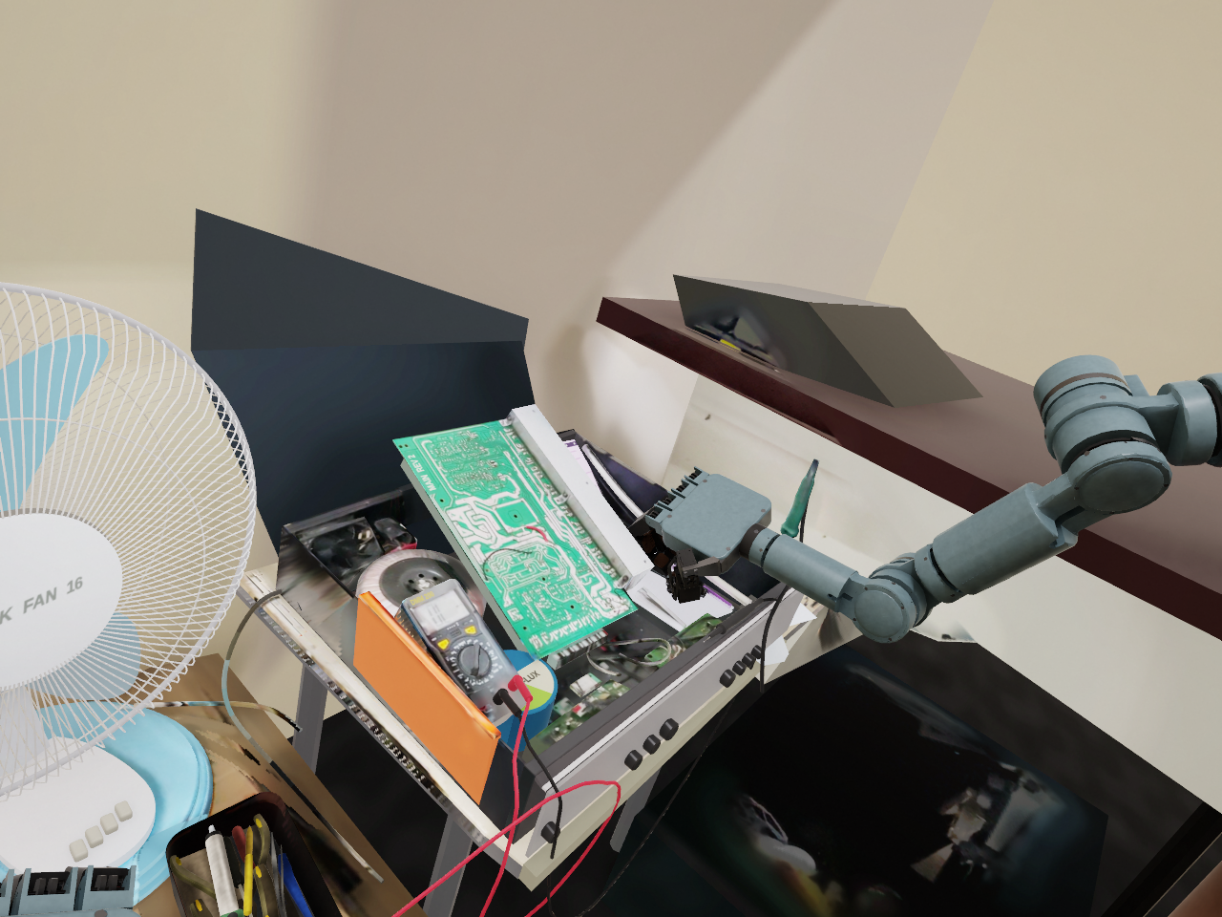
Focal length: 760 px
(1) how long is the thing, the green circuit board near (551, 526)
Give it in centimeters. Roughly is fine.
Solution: 30
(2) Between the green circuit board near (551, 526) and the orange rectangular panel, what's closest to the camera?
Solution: orange rectangular panel
